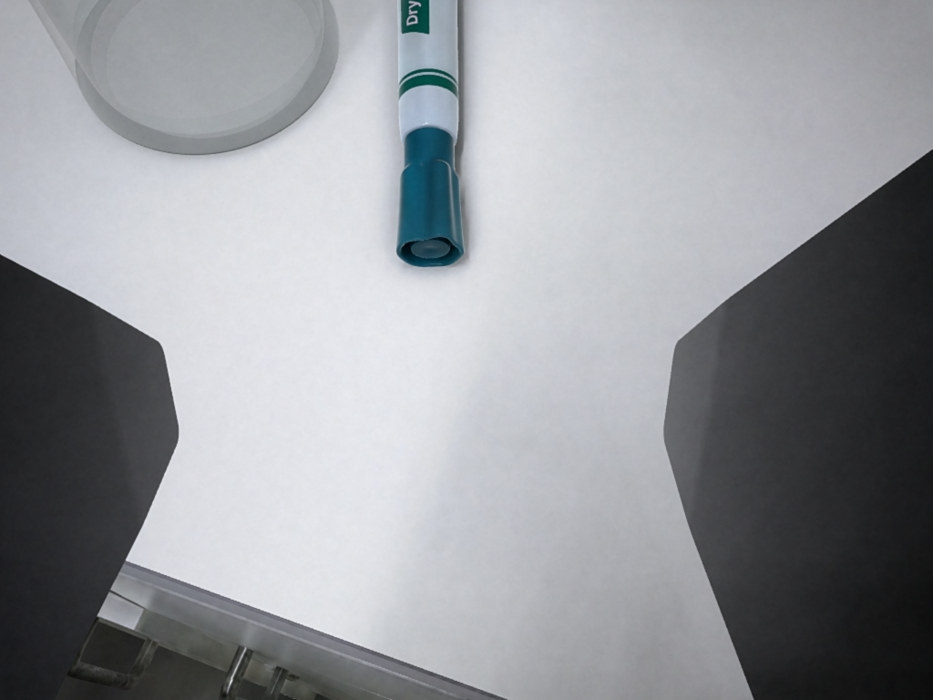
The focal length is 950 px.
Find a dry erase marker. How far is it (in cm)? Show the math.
Position in the image: (419, 28)
Edge pixels: (398, 72), (458, 72)
Apparent size = 458 - 398 = 60 px
True size: about 1.7 cm
Distance = focal length * true size / apparent size = 950 * 1.7 / 60 = 26.9 cm
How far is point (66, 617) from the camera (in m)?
0.073
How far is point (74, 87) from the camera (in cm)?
28.3
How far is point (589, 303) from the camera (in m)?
0.255
